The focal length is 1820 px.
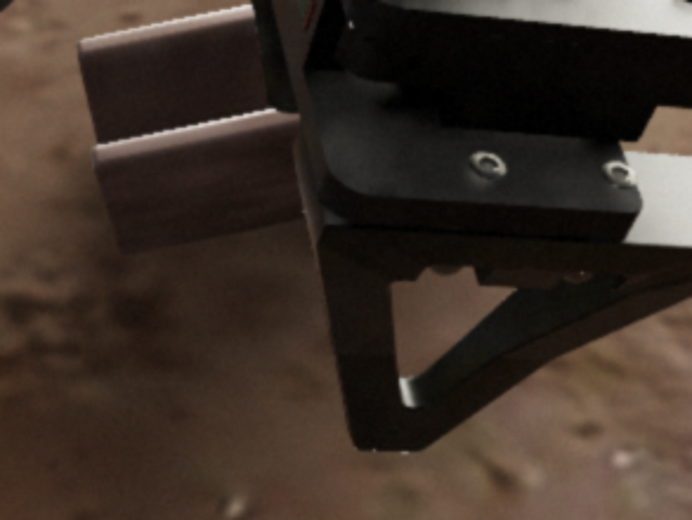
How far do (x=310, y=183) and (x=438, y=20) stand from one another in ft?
0.096

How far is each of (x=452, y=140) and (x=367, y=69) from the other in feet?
0.057

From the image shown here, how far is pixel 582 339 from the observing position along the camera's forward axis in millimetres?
292

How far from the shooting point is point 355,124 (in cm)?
25.3

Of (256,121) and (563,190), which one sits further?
(256,121)

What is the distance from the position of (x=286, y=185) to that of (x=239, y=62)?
0.131 ft

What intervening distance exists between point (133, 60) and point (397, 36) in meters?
0.273

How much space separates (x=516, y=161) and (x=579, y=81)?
0.014 meters

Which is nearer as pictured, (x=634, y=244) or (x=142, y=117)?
(x=634, y=244)

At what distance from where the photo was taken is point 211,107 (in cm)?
51.2

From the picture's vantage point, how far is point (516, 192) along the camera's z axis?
0.252 metres

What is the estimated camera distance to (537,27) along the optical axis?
9.72 inches

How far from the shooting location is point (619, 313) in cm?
28.2

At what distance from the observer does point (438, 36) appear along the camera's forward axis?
0.804 feet

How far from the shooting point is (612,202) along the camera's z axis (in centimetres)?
25.6

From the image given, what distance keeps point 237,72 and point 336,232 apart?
0.268 metres

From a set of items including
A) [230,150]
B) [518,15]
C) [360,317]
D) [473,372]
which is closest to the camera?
[518,15]

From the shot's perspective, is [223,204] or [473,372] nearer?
[473,372]

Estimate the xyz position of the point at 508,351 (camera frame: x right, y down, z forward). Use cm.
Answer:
(2.6, 1.5, 29.5)

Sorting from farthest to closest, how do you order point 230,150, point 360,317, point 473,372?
point 230,150 → point 473,372 → point 360,317

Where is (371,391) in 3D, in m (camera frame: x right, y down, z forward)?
(0.004, 0.022, 0.300)

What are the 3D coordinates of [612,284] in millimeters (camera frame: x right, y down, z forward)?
(40, 4, 273)

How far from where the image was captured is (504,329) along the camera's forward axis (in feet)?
0.976
